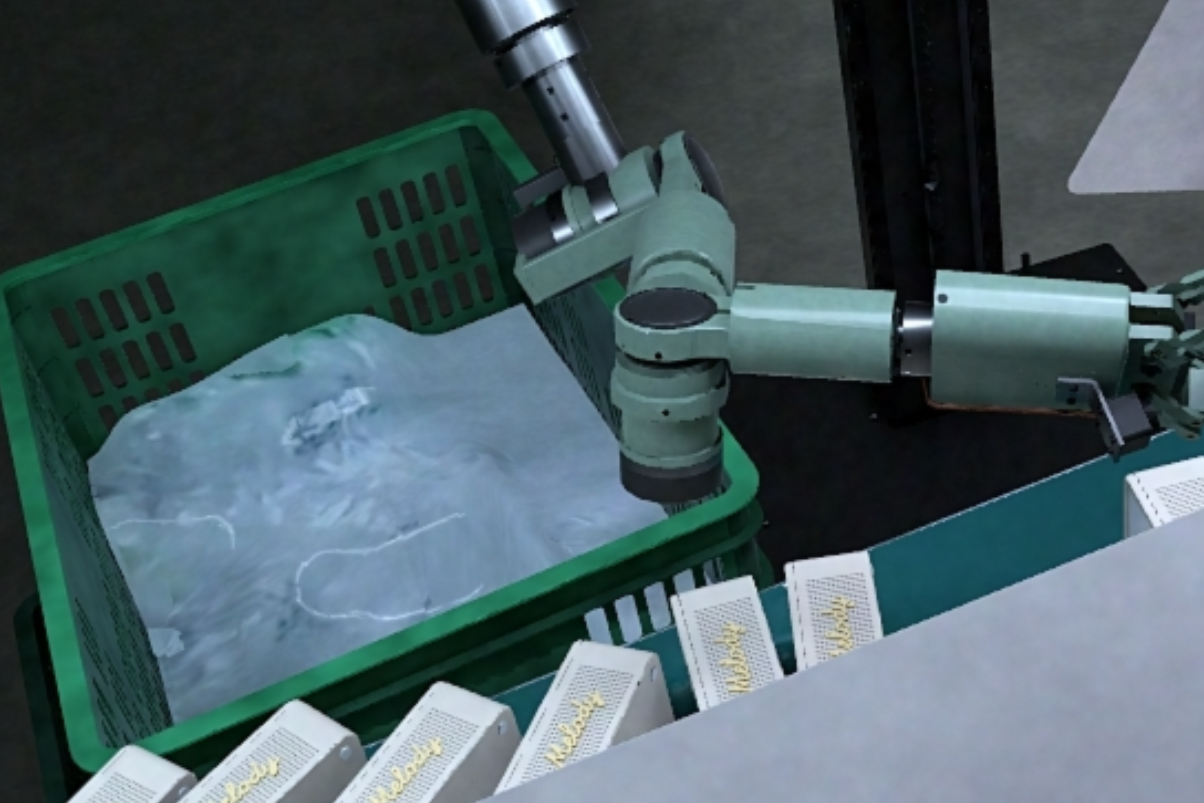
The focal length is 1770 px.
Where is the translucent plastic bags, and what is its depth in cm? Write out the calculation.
Pixel: (414, 381)
Opposite edges: (333, 402), (544, 335)
Size in the image = √((544 − 333)² + (402 − 335)²) = 221 px
Real size ≈ 22.1 cm
Distance = focal length × real size ÷ size in the image = 1770 × 22.1 ÷ 221 = 177.0 cm
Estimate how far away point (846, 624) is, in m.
1.06
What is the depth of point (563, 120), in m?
1.19
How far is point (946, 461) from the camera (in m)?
1.85
